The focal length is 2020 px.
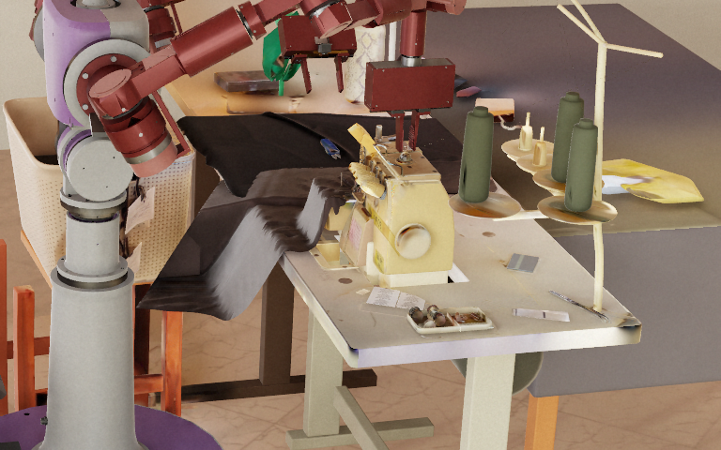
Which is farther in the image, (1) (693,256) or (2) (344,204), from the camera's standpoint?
(1) (693,256)

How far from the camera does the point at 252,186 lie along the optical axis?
13.639 feet

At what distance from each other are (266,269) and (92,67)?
58.1 centimetres

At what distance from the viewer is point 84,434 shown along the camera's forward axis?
3.93m

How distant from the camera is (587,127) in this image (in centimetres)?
351.1

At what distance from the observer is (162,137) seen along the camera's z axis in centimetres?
339.4

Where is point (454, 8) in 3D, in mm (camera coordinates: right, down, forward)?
(170, -390, 3637)

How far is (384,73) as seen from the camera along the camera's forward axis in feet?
12.17

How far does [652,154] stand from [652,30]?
3.390 feet

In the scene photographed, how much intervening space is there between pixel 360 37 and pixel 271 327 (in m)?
0.79

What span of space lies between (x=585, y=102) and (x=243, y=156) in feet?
3.32

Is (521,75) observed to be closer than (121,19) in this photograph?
No

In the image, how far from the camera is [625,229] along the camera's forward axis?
4.16m

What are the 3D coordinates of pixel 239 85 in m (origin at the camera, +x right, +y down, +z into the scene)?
(-0.284, -0.328, 4.759)

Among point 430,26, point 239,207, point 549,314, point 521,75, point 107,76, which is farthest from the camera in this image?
point 430,26

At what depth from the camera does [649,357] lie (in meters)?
4.28

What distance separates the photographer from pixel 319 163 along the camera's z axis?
4.31m

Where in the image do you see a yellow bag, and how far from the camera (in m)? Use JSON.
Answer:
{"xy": [647, 187], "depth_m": 4.278}

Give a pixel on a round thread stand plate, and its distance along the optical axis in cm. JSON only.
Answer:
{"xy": [498, 204], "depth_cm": 354.8}

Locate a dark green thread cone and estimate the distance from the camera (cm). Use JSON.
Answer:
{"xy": [586, 173], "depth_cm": 353.2}
